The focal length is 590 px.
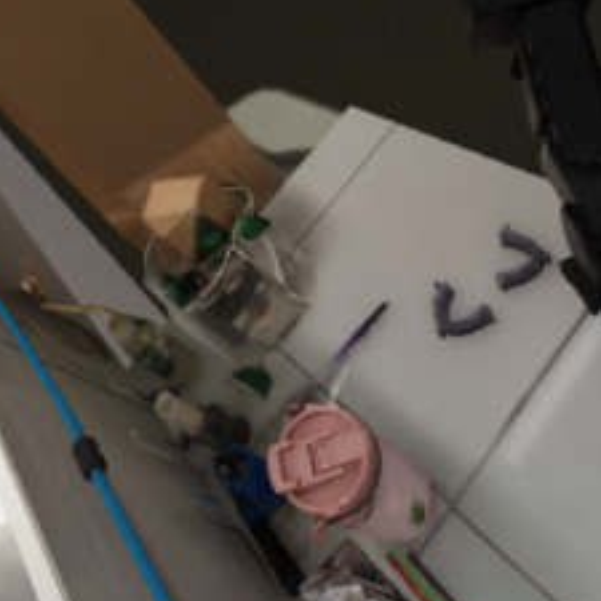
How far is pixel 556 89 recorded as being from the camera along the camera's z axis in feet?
1.625

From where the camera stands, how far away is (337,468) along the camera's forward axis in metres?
0.539

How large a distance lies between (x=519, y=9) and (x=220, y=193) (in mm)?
402

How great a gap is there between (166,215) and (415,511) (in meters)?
0.425

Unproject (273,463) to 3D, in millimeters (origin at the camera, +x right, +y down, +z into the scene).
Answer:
(-27, 135, 557)

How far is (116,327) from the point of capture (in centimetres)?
80.2

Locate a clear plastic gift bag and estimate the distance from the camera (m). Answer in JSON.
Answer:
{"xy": [252, 279], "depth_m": 0.773}

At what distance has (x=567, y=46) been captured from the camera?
1.616ft

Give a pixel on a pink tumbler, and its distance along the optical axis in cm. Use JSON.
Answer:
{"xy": [383, 514], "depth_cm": 58.4}

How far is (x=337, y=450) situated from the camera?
545mm

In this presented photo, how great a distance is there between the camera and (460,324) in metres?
0.748

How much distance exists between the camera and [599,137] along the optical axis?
1.597 ft

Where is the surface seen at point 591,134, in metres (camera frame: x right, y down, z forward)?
(0.240, -0.143, 0.488)

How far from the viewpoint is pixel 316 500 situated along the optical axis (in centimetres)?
54.6

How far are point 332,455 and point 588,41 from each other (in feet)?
1.387
